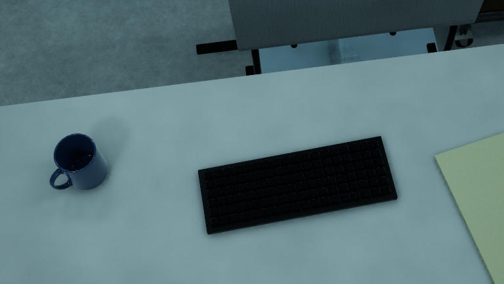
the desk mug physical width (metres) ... 0.1
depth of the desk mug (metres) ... 1.4
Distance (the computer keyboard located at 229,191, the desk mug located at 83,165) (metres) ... 0.3
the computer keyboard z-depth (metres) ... 1.4
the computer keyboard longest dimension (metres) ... 0.4
